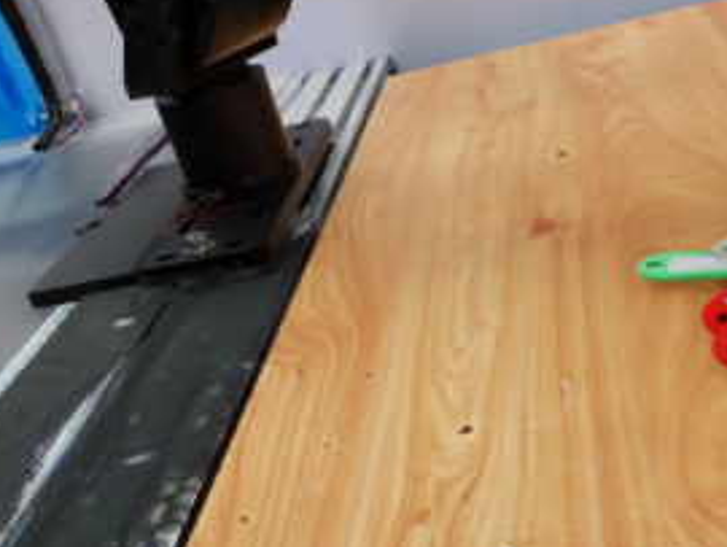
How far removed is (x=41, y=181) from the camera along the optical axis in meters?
0.71

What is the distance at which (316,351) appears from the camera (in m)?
0.36

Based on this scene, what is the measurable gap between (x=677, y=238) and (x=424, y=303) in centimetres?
10.6

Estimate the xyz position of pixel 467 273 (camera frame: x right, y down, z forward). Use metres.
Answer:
(0.045, 0.000, 0.384)

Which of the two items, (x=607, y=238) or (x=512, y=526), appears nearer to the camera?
(x=512, y=526)

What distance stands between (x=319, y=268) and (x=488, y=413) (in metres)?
0.16

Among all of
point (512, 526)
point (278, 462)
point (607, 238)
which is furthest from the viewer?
point (607, 238)

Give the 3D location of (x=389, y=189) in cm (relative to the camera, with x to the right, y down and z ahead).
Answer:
(1.5, -4.5, 50.2)

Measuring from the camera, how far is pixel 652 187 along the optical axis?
409 mm

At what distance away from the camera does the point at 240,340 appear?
1.251 ft

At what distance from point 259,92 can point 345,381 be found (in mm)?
212

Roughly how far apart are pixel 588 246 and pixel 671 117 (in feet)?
0.49

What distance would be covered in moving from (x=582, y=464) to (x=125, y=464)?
162 mm

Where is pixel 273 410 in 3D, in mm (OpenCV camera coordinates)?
(-32, 50, 329)

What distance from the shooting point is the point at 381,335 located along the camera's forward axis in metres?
0.36

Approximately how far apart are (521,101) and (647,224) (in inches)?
8.80

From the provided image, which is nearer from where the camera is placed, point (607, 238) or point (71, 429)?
point (71, 429)

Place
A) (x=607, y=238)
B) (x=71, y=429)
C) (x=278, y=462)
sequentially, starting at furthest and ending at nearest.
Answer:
(x=607, y=238), (x=71, y=429), (x=278, y=462)

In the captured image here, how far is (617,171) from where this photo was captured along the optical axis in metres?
0.44

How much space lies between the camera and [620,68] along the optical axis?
584 millimetres

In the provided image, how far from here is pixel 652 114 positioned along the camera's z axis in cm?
49.3

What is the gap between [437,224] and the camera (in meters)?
0.44

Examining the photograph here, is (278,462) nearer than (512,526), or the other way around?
(512,526)
